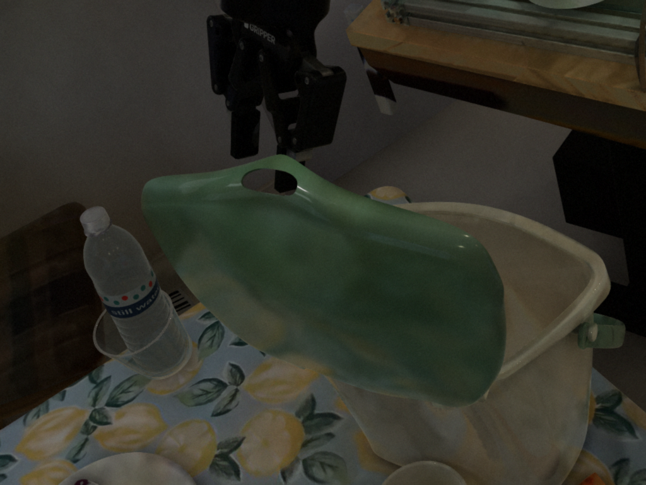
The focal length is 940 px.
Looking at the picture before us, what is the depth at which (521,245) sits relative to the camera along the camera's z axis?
2.714 ft

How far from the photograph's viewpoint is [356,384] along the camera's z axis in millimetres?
726

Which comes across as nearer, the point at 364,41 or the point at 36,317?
the point at 364,41

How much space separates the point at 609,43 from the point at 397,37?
303mm

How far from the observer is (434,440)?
851 millimetres

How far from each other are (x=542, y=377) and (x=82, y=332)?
1.088 meters

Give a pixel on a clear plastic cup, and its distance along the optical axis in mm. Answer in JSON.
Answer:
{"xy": [172, 352], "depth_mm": 1074}

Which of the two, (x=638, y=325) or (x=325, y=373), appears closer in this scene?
(x=325, y=373)

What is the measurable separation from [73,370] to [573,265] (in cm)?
107.5

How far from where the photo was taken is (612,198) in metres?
1.763

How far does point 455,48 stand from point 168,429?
0.602 m

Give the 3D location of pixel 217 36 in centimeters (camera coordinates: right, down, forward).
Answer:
(-7.7, -15.1, 69.0)

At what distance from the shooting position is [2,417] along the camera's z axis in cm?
170.8

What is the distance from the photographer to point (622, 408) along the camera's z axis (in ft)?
2.945

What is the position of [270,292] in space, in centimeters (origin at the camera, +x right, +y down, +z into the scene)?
(-3.4, 3.2, 61.5)

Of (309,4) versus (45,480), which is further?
(45,480)

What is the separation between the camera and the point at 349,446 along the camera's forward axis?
0.964 m

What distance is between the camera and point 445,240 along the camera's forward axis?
0.534m
